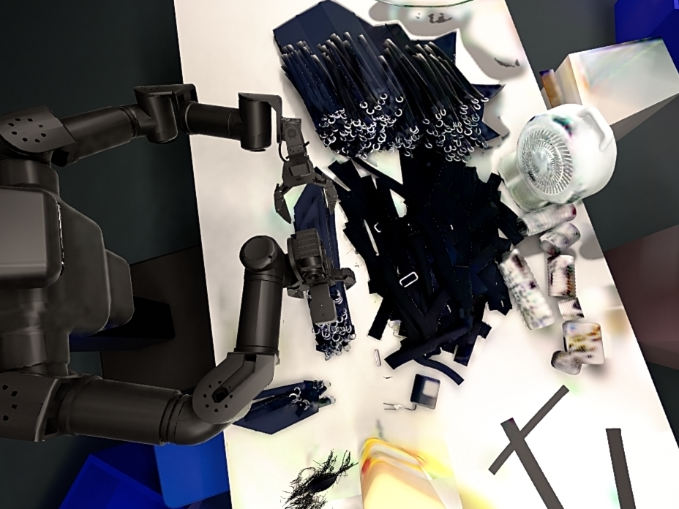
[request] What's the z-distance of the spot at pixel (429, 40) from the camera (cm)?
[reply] Depth: 124.8 cm.
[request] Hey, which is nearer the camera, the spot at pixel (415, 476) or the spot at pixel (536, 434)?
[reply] The spot at pixel (415, 476), I think.
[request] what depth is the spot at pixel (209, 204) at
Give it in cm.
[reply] Roughly 114.4 cm.
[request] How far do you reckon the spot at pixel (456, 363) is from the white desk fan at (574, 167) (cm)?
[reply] Roughly 58.5 cm in a straight line.
